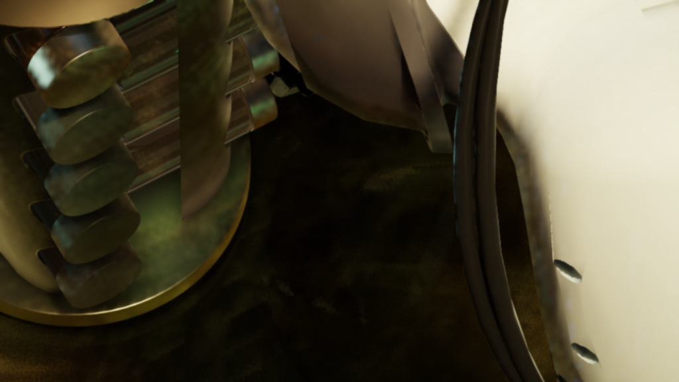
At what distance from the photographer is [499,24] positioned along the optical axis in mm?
671

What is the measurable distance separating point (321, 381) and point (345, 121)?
0.514ft

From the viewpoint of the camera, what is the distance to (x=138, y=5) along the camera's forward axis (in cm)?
103.5

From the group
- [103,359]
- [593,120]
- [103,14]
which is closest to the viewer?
[593,120]

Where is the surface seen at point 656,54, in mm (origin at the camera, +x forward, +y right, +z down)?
(707, 91, -39)

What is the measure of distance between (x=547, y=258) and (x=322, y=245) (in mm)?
622

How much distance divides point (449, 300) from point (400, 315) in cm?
2.8

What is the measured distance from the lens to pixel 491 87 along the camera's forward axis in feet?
2.213

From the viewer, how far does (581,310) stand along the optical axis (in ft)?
2.405

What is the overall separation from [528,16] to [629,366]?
108 mm

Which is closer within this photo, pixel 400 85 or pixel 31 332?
pixel 400 85

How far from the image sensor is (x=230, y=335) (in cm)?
133.2

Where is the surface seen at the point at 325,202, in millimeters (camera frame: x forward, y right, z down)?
(1368, -8, 6)

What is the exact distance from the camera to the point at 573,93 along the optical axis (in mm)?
716

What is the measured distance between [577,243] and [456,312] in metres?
0.626

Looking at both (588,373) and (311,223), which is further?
(311,223)

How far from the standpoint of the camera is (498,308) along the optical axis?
0.693 metres

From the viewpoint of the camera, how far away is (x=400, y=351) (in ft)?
4.371

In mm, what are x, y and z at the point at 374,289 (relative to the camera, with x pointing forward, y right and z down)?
(1347, 19, 54)

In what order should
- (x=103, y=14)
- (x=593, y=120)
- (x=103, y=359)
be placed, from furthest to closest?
(x=103, y=359) → (x=103, y=14) → (x=593, y=120)

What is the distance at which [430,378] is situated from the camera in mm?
1327

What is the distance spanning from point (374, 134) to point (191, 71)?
0.727 ft

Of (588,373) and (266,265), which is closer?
(588,373)
